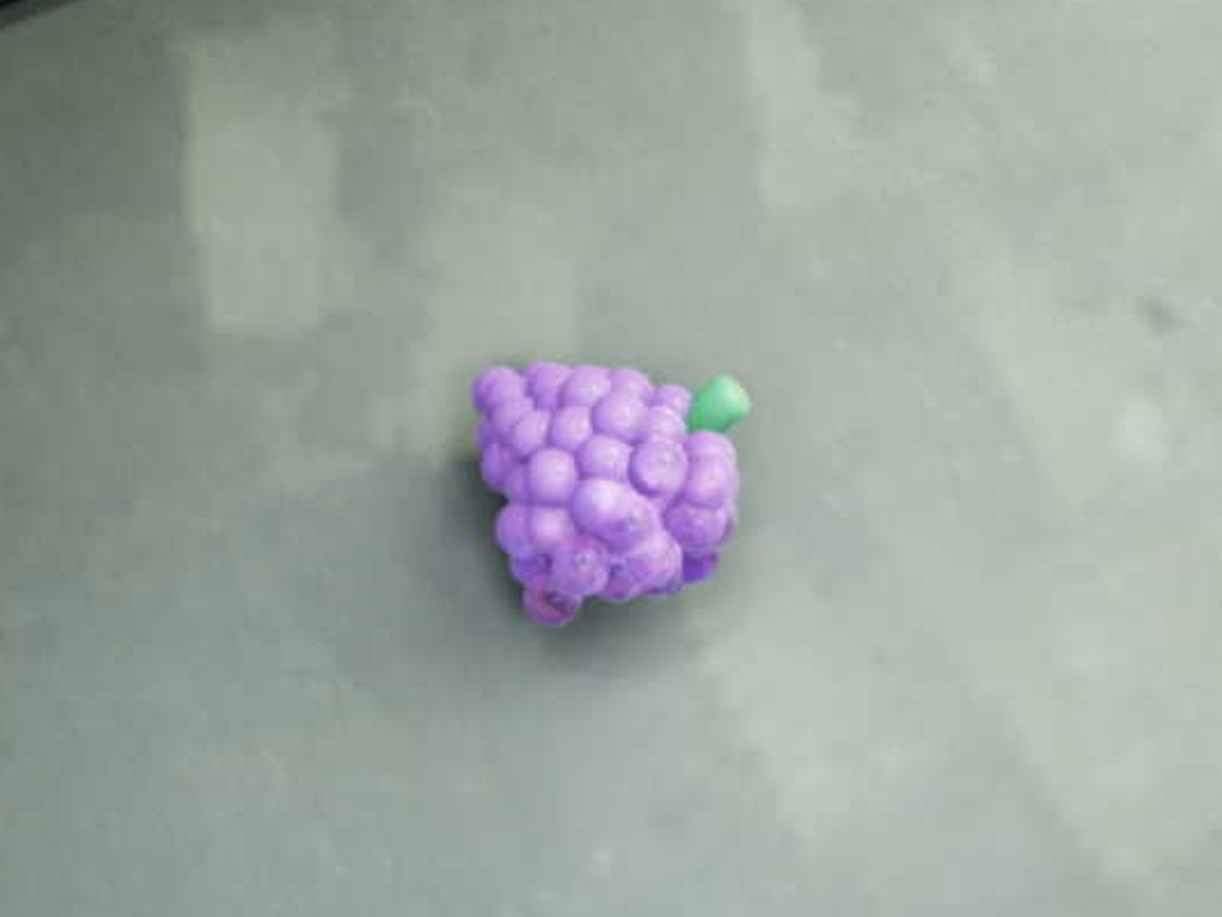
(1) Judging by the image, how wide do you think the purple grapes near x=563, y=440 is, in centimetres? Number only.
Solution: 4.7
